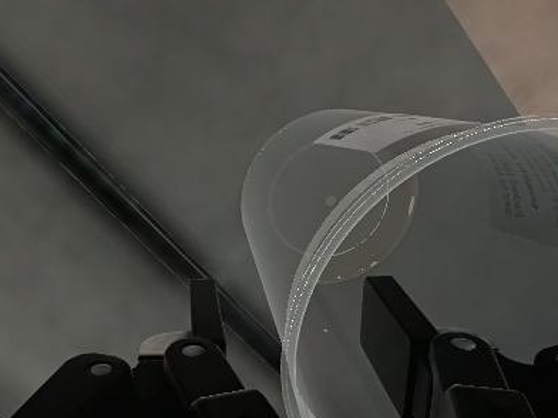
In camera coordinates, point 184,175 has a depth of 10.7 inches.
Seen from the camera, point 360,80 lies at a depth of 11.1 inches.
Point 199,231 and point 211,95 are 2.4 inches apart.
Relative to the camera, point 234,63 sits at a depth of 10.4 inches.
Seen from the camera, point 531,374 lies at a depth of 5.1 inches.
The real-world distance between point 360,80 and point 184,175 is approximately 3.4 inches.
